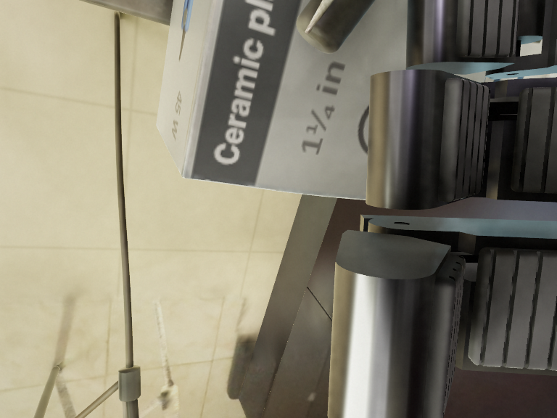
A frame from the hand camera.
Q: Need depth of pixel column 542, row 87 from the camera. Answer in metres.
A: 0.078
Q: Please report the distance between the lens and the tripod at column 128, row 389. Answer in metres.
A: 0.516
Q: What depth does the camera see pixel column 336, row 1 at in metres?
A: 0.087
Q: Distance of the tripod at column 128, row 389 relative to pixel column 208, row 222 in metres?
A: 0.523
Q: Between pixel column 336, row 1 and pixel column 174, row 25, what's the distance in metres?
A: 0.077
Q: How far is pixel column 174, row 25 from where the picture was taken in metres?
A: 0.142
